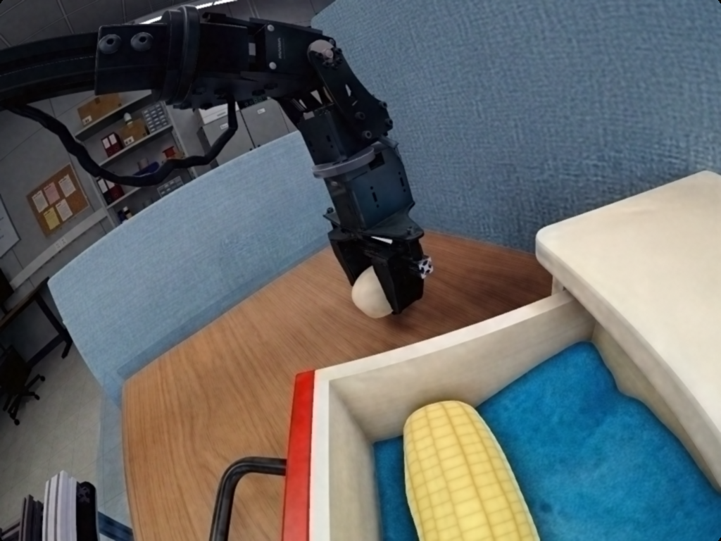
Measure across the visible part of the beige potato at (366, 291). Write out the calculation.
True size ~ 3.3 cm
Edge pixels: (359, 276), (378, 317)
Size in the image = sqrt((378 - 359)**2 + (317 - 276)**2) = 45 px
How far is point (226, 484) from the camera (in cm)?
11.1
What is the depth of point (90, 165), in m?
0.092
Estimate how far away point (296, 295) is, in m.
0.317
